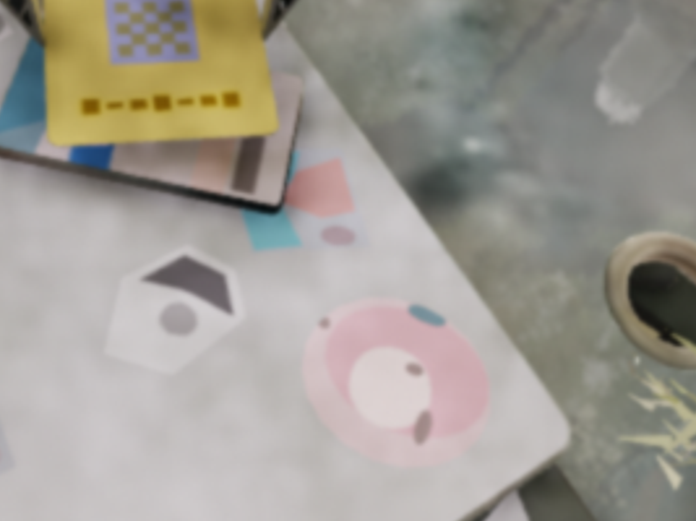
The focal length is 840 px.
Question: Need the closer of the small yellow card at pixel 134,66 and the tan hole collar at pixel 619,272 to the camera.
Answer: small yellow card

Question: Which of pixel 233,199 and the laptop at pixel 97,488 is at the greater distance from the camera?
Answer: pixel 233,199

Question: Give me the depth of pixel 168,360. In centimetres, please. Number only.
Answer: 27.6

Question: Out of pixel 428,259 and pixel 220,418, which one is the farther away?
Answer: pixel 428,259

Question: Quick one: depth of pixel 308,269 (centimetres)? Number only.
Answer: 30.2

Question: Find the real distance, not the image one, between the laptop at pixel 97,488 and pixel 428,259. In centimetres, please. Number only.
Answer: 14.0

Question: please estimate depth for pixel 410,233
In centimetres, please. Number only.
Answer: 31.9

